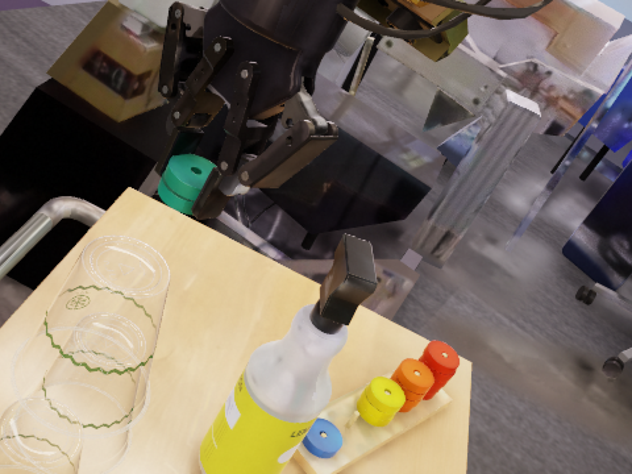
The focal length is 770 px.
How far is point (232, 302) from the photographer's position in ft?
2.66

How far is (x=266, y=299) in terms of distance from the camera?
0.84 meters

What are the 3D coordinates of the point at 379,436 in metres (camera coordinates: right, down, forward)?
(0.061, 0.190, 0.738)

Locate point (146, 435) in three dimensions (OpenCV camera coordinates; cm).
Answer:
(-14.1, 16.5, 63.7)

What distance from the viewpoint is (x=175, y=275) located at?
0.80 m

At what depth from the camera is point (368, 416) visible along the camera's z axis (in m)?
0.74

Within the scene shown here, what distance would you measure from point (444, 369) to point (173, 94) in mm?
434

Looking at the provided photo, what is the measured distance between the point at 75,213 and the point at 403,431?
43.1 cm

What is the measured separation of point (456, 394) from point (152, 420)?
14.12 inches

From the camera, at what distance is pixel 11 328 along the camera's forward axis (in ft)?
2.16

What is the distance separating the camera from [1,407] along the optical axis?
596 millimetres

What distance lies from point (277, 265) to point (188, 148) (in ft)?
1.36

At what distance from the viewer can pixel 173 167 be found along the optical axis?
0.47 meters

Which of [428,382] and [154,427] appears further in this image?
[428,382]

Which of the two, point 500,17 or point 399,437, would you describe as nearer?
point 500,17

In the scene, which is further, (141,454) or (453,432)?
(453,432)

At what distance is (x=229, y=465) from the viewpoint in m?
0.60
